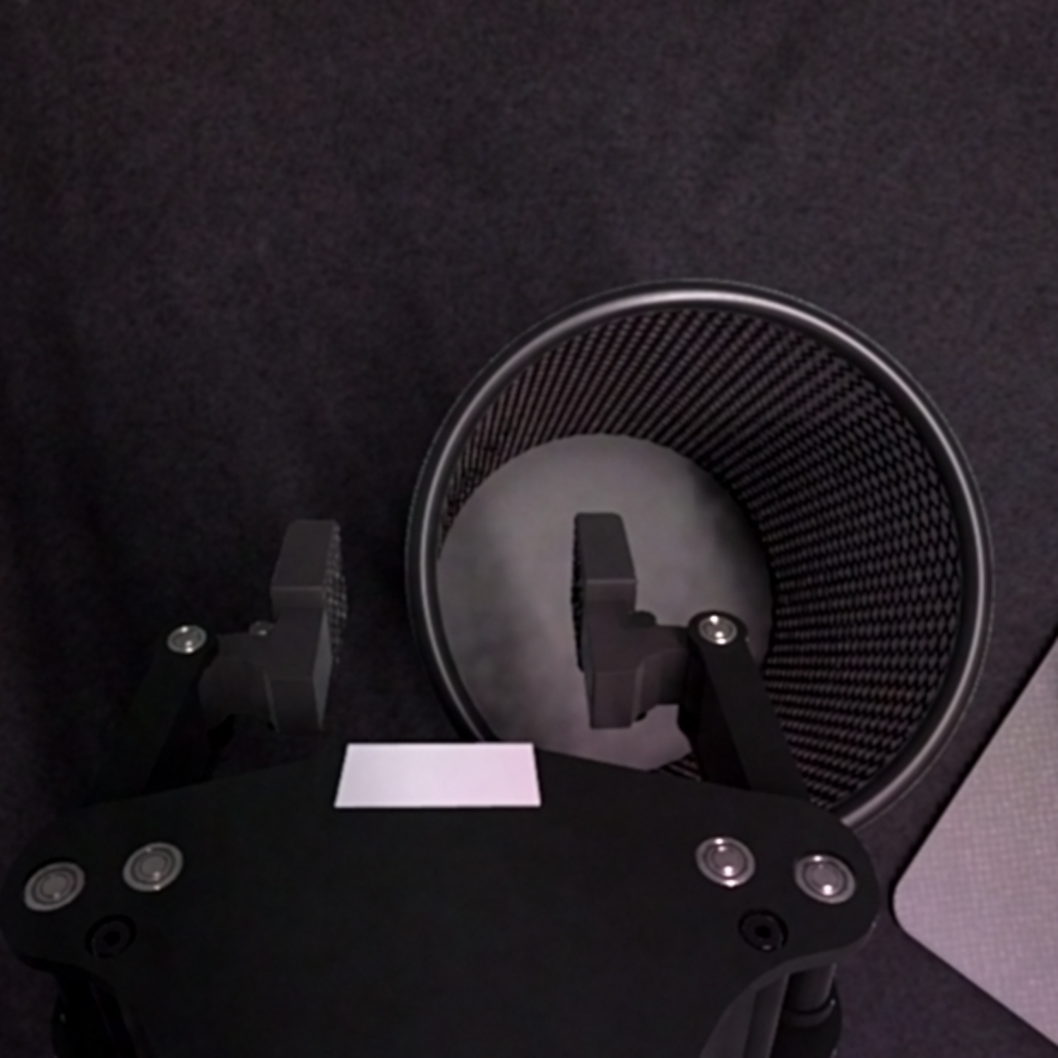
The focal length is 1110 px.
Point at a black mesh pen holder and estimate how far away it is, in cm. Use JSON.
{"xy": [480, 492], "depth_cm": 26.0}
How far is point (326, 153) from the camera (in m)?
0.28
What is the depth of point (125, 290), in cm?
27.2
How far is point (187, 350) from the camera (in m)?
0.27
